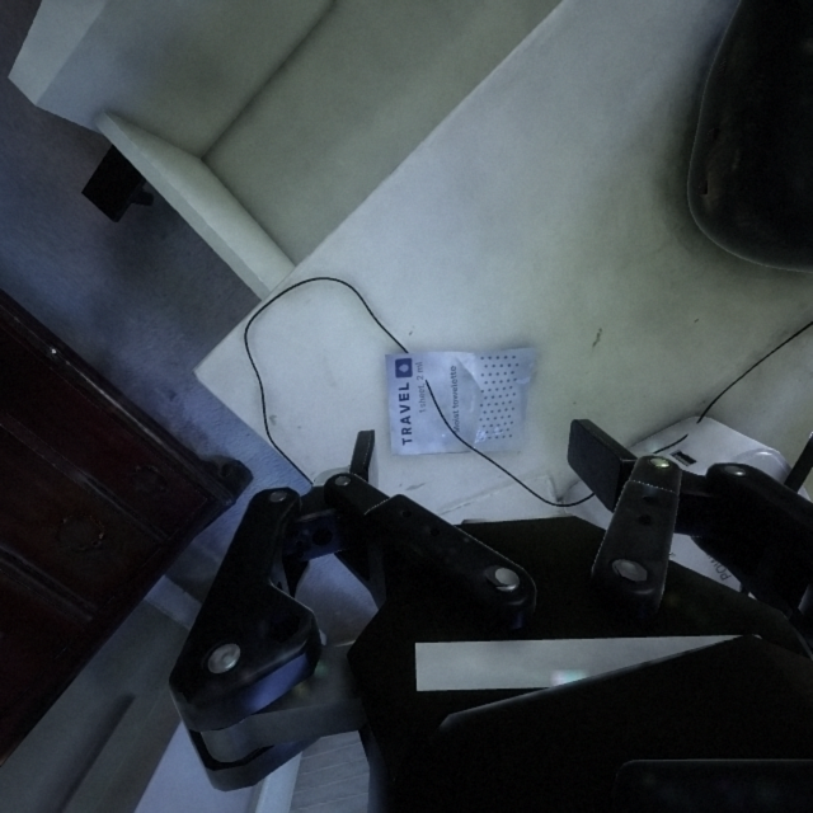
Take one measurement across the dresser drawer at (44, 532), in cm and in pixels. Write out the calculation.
True size ≈ 14.7 cm
Opposite edges: (21, 563), (80, 486)
Apparent size = √((80 - 21)² + (563 - 486)²) = 97 px
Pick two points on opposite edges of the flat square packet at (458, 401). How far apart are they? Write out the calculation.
True size ≈ 7.6 cm
Opposite edges: (388, 404), (526, 399)
Apparent size = √((526 - 388)² + (404 - 399)²) = 138 px
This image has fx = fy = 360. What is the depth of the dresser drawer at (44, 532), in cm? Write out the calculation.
Depth = focal length · true size / apparent size = 360 · 14.7 / 97 = 54.6 cm
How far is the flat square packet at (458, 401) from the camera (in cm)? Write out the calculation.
Depth = focal length · true size / apparent size = 360 · 7.6 / 138 = 19.8 cm
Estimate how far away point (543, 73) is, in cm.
15.1
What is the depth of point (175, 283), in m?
0.83
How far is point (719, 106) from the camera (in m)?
0.14
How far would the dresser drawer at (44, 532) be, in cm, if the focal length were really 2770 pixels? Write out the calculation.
Depth = focal length · true size / apparent size = 2770 · 14.7 / 97 = 419.8 cm
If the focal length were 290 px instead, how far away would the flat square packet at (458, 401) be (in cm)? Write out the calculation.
Depth = focal length · true size / apparent size = 290 · 7.6 / 138 = 16.0 cm
